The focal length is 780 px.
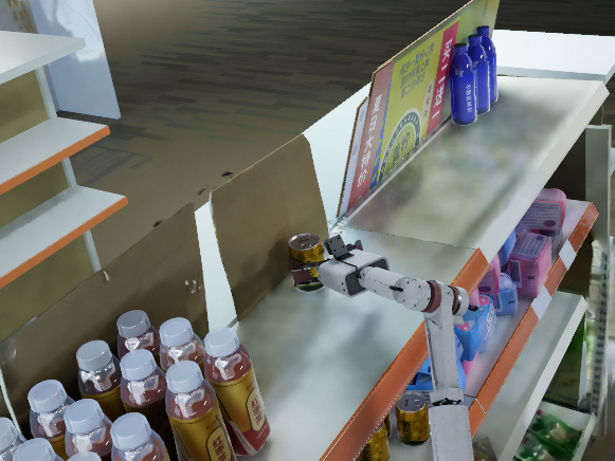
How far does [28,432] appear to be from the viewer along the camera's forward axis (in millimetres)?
1005

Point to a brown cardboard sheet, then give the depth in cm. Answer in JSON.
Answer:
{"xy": [289, 206], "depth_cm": 143.2}

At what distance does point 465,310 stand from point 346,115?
1033mm

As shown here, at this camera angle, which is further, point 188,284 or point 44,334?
point 188,284

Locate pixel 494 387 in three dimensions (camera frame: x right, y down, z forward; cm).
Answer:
(40.4, 33.9, 168.9)

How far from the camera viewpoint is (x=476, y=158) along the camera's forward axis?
1.788 metres

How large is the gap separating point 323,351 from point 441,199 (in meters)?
0.532

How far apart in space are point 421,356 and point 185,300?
0.387m

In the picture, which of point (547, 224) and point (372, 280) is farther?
point (547, 224)

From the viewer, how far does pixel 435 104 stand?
1920 millimetres

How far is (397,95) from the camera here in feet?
5.552

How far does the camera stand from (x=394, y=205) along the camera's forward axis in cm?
164.6

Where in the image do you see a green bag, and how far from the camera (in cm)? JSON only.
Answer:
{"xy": [546, 453], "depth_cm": 248.9}

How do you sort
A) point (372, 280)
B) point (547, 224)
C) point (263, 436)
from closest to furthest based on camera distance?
point (263, 436), point (372, 280), point (547, 224)

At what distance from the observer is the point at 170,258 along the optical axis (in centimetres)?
117.6

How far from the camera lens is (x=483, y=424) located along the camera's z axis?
79.85 inches

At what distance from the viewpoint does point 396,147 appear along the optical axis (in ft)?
5.859

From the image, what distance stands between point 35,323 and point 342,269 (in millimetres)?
478

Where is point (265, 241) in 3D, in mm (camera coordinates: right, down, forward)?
(-75, 20, 1383)
